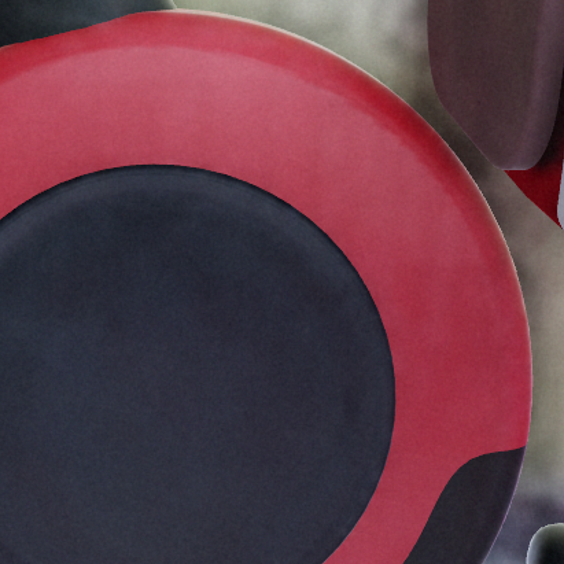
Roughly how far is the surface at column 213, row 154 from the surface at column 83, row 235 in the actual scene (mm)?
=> My estimate is 15 mm.
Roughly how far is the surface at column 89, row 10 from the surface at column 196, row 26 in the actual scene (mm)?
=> My estimate is 10 mm.
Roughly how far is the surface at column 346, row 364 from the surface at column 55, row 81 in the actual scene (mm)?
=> My estimate is 39 mm.
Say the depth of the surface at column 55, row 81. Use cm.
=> About 13.9 cm.
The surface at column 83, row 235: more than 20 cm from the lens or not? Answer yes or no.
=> no
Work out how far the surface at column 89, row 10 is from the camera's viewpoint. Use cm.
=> Roughly 14.0 cm from the viewpoint.
